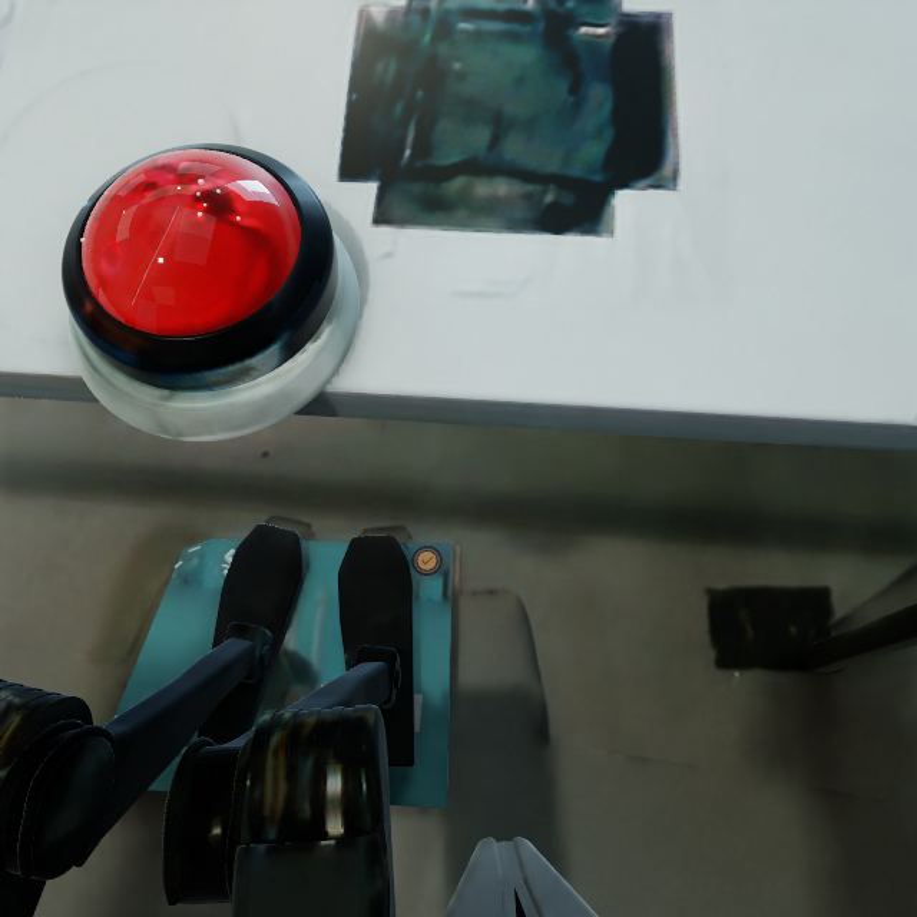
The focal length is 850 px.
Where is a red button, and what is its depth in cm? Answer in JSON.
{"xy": [155, 310], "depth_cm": 29.7}
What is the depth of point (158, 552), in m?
1.080
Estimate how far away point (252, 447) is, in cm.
113.0
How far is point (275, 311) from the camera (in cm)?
30.7
